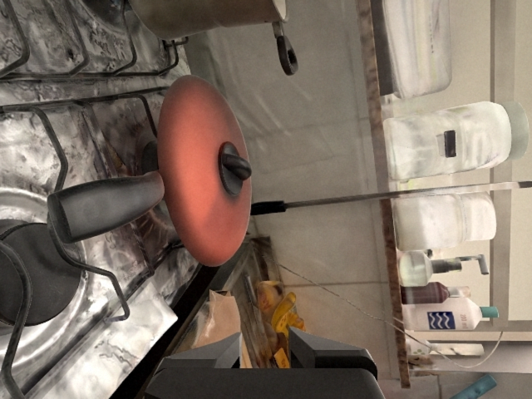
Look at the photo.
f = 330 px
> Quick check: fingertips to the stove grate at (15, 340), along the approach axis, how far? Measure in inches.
0.4in.
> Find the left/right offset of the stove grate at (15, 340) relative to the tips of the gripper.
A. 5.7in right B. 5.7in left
B. 5.7in left
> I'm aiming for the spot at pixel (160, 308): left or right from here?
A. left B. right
A. left
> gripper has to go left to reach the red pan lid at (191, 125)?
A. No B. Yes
B. Yes
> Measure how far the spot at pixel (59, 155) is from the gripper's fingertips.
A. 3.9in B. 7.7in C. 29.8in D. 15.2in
B. 7.7in
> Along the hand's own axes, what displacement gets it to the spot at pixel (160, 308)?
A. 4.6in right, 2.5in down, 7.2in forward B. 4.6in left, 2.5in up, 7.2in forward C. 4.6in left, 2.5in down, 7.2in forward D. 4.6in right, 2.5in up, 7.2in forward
C. 4.6in left, 2.5in down, 7.2in forward
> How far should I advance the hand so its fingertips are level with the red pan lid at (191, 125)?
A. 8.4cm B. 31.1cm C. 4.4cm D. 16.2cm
D. 16.2cm
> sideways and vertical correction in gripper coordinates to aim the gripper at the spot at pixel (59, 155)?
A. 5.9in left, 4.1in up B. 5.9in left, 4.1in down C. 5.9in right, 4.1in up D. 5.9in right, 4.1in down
A. 5.9in left, 4.1in up
